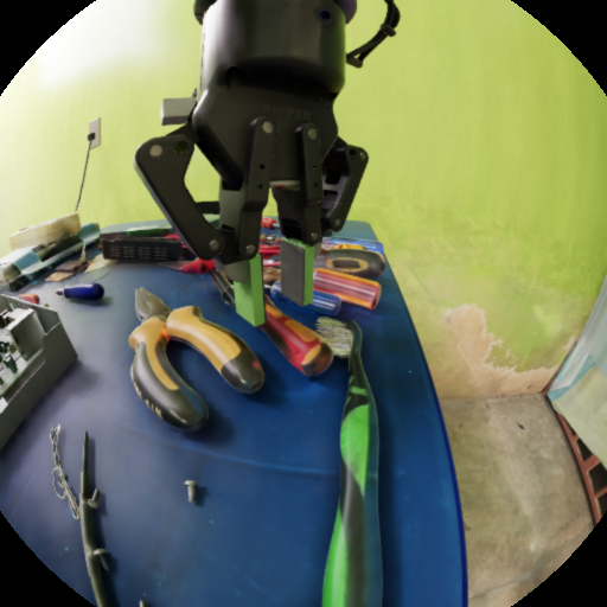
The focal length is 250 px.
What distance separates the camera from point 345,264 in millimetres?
235

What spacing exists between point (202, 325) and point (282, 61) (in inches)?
5.81

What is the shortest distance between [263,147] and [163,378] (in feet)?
0.388

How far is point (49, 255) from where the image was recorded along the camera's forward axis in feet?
0.907

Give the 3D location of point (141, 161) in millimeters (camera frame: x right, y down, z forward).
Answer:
(-59, -52, 69)

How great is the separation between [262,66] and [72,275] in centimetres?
37.0

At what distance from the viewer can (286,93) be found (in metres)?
0.092

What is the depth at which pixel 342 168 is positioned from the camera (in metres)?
0.140

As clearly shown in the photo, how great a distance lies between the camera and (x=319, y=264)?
243 mm

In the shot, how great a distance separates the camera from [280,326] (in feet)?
0.477

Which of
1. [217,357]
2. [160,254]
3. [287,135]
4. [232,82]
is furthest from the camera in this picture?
[160,254]

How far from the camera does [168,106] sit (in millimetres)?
133

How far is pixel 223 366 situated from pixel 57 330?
0.401ft

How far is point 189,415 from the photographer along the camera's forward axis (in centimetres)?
9.5

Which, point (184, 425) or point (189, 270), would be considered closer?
point (184, 425)

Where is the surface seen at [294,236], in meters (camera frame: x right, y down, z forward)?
(-0.006, -0.043, 0.158)

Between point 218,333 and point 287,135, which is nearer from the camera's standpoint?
point 287,135

